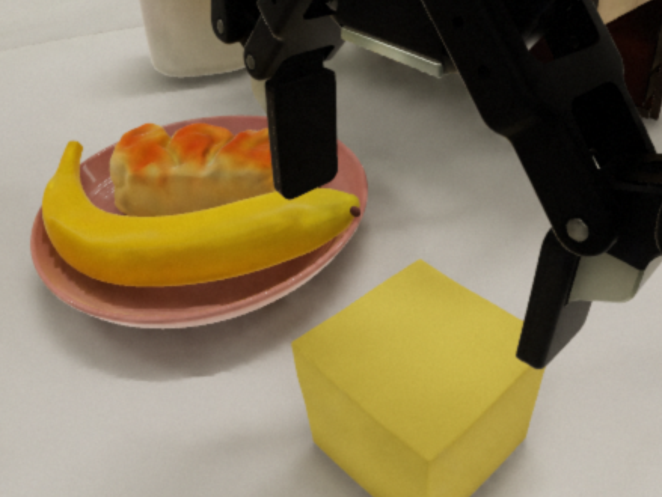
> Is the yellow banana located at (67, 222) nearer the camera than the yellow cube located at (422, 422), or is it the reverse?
the yellow cube
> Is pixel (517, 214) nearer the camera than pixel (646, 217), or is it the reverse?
pixel (646, 217)
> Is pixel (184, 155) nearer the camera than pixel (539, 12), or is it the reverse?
pixel (539, 12)
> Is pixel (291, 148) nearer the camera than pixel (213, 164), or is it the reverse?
pixel (291, 148)
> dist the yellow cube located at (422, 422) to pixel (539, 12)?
about 110 millimetres
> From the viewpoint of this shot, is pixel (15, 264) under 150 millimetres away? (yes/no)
no
